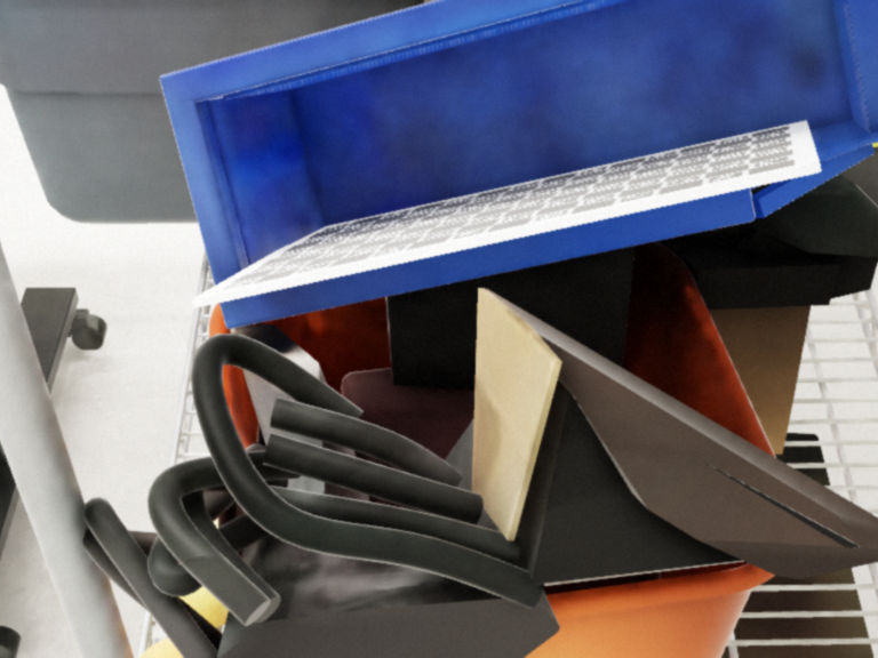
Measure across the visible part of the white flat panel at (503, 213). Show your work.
Physical size ≈ 29.5 cm
Edges: (240, 270), (815, 146)
Apparent size = √((815 − 240)² + (270 − 146)²) = 588 px
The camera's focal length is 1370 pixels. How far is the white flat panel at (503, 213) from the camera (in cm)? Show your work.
Distance from the camera = focal length × physical size ÷ apparent size = 1370 × 29.5 ÷ 588 = 68.7 cm
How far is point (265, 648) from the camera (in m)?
0.592
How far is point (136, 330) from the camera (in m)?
2.046
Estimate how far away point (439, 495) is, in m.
0.584
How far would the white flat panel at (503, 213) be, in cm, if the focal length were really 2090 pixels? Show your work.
Distance from the camera = focal length × physical size ÷ apparent size = 2090 × 29.5 ÷ 588 = 104.9 cm
